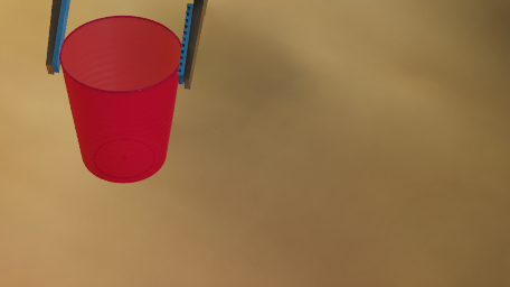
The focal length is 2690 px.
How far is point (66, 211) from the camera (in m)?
1.80
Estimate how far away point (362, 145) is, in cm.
187.0
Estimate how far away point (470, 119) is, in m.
1.90
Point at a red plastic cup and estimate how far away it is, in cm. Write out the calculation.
Pixel: (124, 142)
Endpoints: (108, 181), (123, 15)
Apparent span = sqrt((123 - 108)^2 + (181 - 15)^2) = 167 px
Physical span: about 10.1 cm
Distance from the camera = focal length * physical span / apparent span = 2690 * 10.1 / 167 = 162.7 cm
